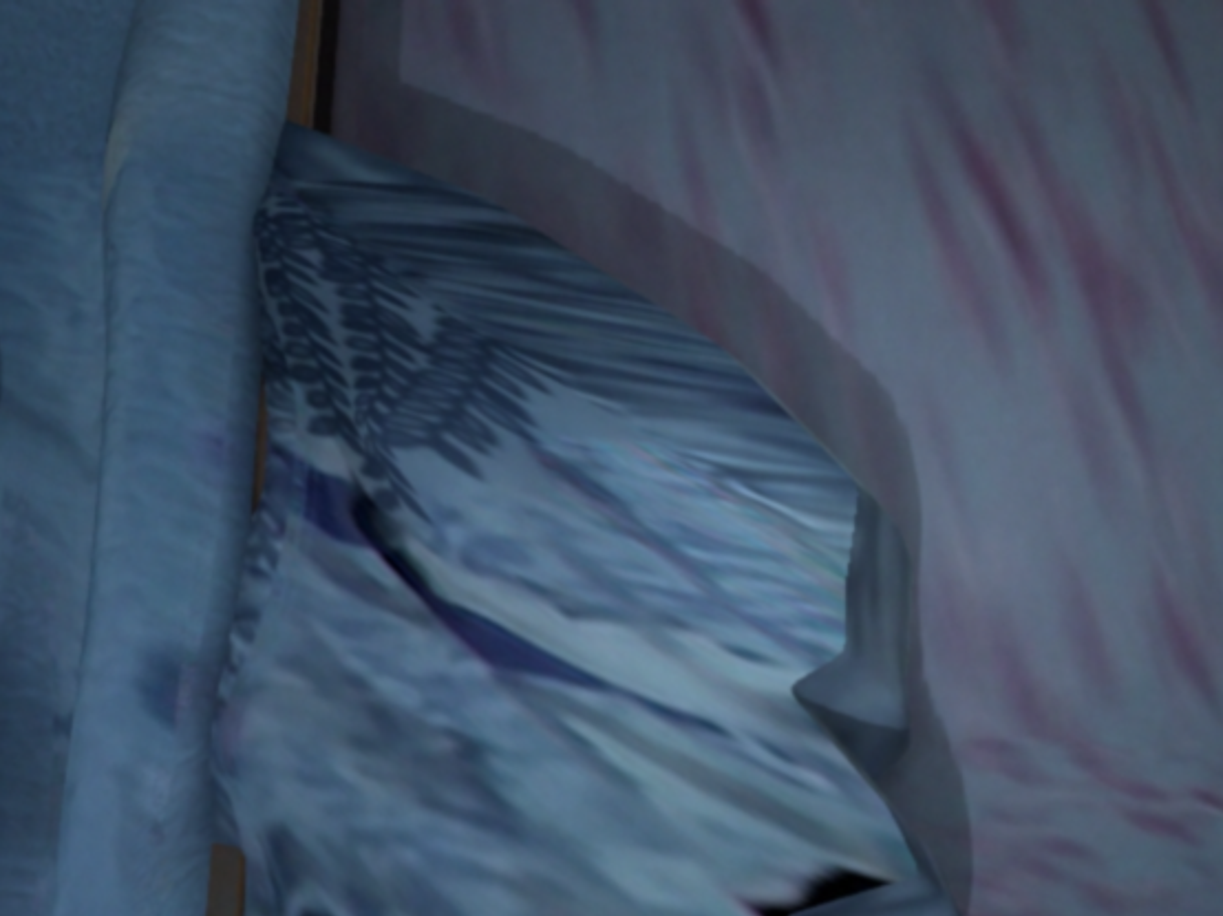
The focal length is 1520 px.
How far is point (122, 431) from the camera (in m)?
0.61
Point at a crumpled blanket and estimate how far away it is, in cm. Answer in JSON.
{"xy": [519, 767], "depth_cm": 61.2}
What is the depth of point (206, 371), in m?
0.63
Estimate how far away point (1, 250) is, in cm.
72.9
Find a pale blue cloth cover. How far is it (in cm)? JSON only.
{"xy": [162, 301], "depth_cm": 62.7}
